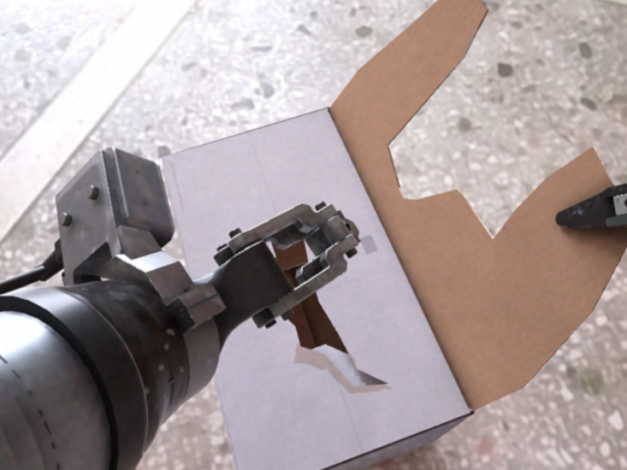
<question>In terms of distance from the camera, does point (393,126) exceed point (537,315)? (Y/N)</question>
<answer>Y.</answer>
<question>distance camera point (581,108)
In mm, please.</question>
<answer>668 millimetres, roughly.</answer>
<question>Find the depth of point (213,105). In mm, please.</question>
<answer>677 millimetres from the camera.</answer>
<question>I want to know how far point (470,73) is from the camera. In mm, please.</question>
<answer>701 millimetres.</answer>
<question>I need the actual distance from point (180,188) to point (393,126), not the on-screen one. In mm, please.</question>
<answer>Approximately 180 millimetres.</answer>
